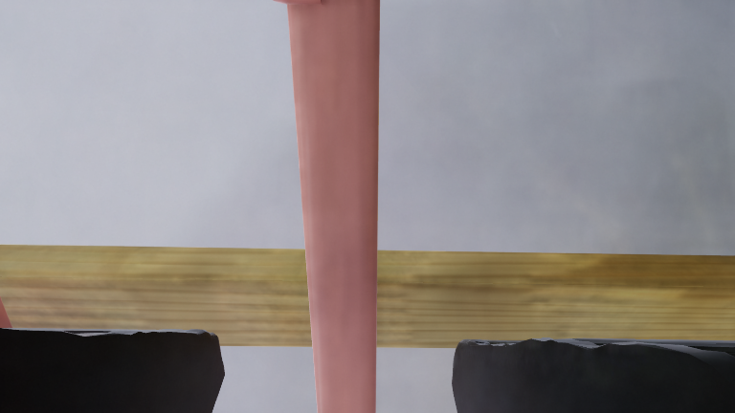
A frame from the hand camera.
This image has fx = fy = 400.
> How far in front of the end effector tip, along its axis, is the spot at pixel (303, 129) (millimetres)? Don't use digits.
Eighteen millimetres
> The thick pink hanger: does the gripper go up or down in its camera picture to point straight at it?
Up
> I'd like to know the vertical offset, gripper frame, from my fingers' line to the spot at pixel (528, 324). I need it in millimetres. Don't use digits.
Sixty-two millimetres down
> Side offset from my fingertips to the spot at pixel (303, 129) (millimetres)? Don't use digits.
Seven millimetres left
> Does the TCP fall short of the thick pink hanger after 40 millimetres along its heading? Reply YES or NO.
NO
